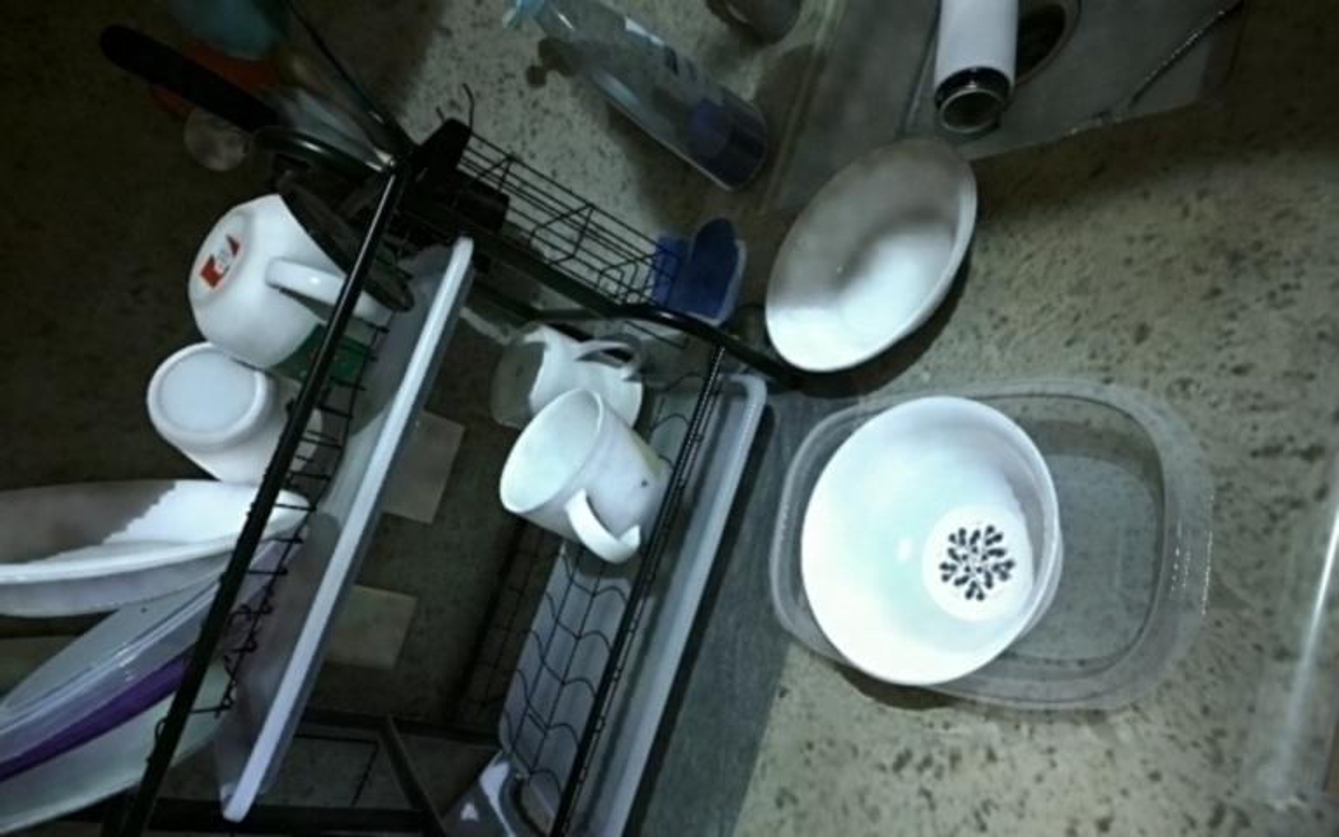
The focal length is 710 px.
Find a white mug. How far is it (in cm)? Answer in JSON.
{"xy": [581, 473], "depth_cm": 48.6}
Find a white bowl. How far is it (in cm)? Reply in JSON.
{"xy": [971, 490], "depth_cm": 41.1}
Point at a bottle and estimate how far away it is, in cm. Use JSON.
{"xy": [609, 49], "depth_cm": 64.5}
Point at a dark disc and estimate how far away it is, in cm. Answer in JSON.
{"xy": [299, 192], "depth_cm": 43.0}
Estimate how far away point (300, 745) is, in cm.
64.0
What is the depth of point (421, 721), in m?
0.67
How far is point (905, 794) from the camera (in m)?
0.39
